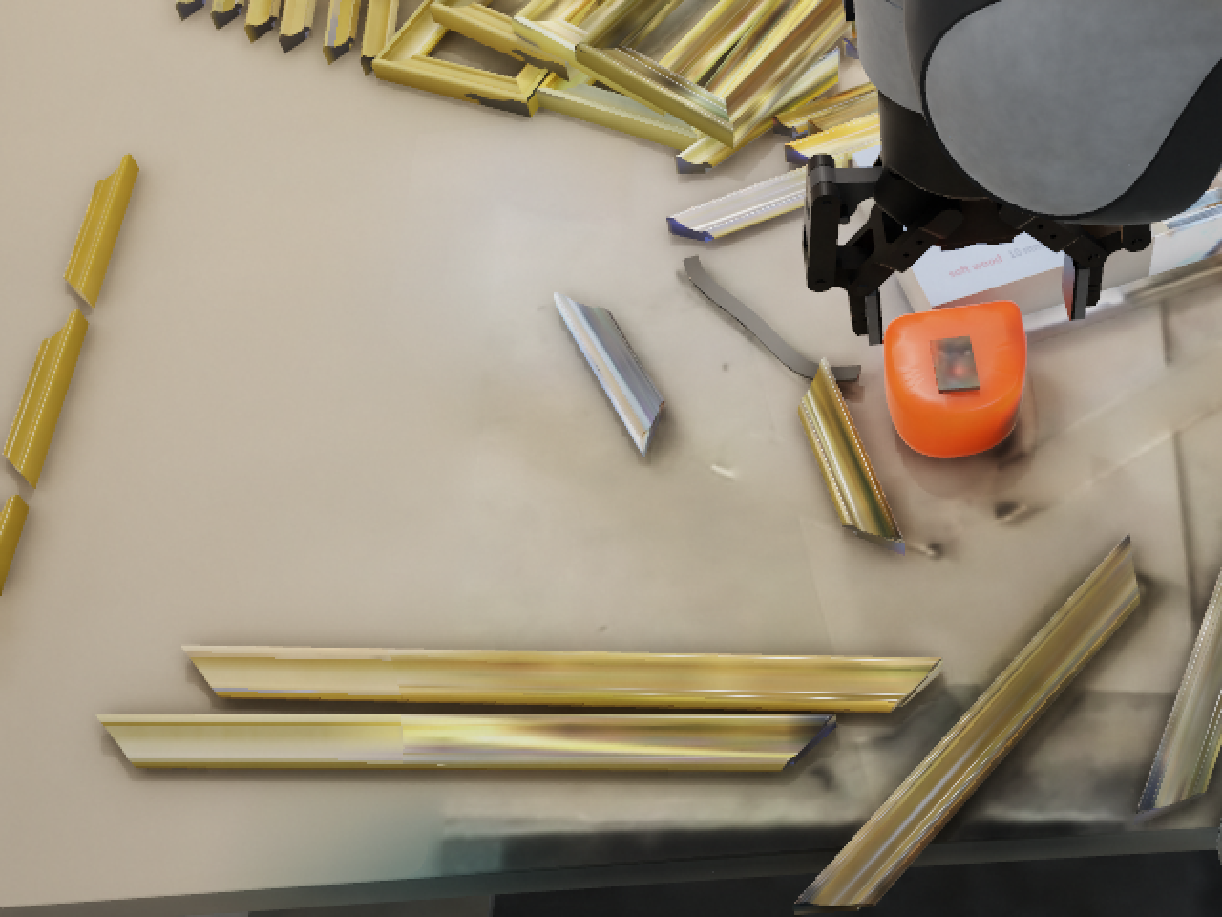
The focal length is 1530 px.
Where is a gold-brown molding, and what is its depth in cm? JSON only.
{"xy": [923, 812], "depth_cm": 63.5}
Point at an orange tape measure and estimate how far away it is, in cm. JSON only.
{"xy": [940, 352], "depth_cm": 73.2}
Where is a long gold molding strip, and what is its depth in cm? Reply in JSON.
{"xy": [598, 671], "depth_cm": 68.9}
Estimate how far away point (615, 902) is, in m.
1.13
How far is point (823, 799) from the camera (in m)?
0.65
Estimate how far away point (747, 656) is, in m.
0.68
